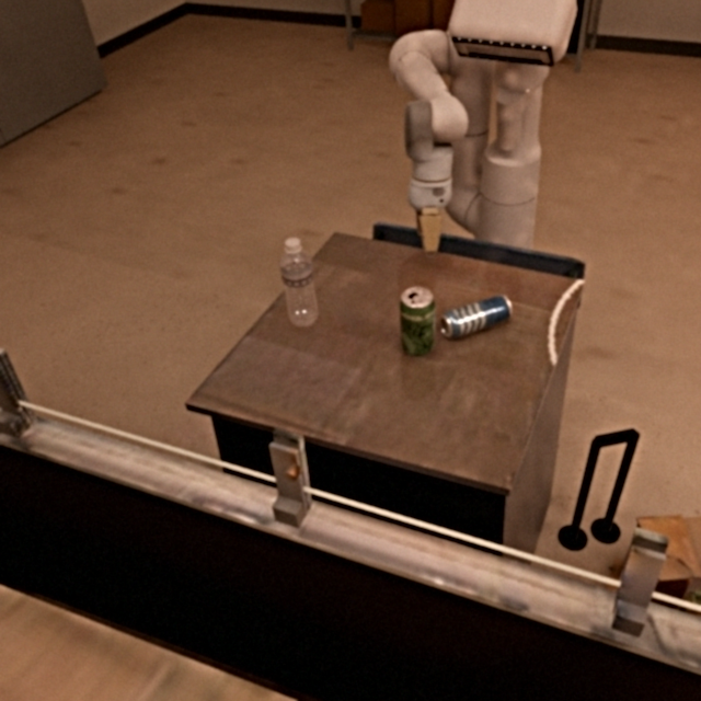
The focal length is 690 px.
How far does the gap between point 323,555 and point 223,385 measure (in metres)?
0.381

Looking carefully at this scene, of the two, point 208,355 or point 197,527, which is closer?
point 197,527

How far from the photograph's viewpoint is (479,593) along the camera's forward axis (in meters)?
0.995

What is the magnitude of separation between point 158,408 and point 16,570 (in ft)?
2.405

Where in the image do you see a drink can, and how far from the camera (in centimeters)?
[463, 320], 131.9 centimeters

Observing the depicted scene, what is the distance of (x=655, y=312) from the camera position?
259.0 cm

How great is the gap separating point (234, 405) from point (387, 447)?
0.296 m

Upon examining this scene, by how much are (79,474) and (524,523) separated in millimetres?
887

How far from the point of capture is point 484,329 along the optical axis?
4.467 feet

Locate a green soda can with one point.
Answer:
(413, 320)

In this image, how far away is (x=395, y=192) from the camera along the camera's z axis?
3.399m

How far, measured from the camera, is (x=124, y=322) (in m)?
2.784

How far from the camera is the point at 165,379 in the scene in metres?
2.515

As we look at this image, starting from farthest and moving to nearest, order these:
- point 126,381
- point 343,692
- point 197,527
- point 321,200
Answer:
point 321,200 → point 126,381 → point 343,692 → point 197,527

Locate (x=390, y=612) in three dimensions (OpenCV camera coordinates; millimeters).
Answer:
(66, 435, 1143)

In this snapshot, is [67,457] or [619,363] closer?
[67,457]

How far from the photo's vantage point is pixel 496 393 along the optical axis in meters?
1.230

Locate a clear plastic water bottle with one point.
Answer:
(302, 308)

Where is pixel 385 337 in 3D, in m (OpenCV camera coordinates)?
(0.068, -0.025, 1.364)

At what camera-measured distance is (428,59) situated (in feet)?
5.033
